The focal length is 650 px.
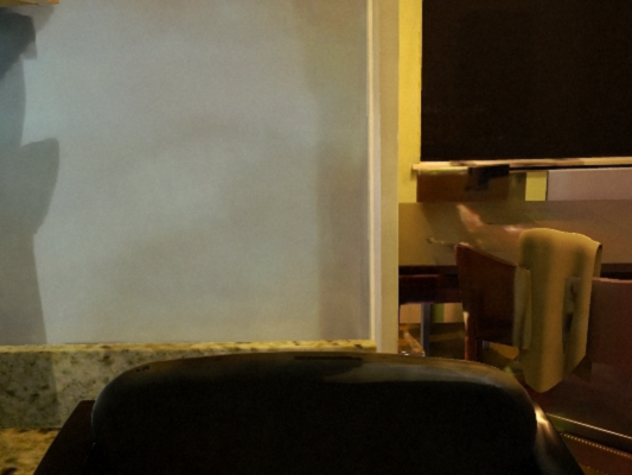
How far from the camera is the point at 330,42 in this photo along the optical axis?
2.197ft

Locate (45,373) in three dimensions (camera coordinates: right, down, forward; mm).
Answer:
(-311, 156, 748)

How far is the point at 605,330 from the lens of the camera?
1.325 m

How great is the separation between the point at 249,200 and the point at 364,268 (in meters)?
0.149

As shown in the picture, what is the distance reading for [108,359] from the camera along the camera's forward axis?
2.436ft

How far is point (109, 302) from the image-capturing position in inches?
29.46

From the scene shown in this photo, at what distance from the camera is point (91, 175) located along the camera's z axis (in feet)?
2.330

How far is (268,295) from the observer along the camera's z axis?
2.434ft

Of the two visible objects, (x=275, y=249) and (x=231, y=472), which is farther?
(x=275, y=249)

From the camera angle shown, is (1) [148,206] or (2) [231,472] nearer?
(2) [231,472]

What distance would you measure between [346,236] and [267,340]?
15.3cm

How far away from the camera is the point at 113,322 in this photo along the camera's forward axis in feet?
2.476

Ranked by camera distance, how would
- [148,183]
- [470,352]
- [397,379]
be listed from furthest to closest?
[470,352], [148,183], [397,379]

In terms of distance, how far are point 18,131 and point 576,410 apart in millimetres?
1315

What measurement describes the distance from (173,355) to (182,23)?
36.1 cm

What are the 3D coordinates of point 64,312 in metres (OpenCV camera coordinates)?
(-0.291, 0.087, 0.753)

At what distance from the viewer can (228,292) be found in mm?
742
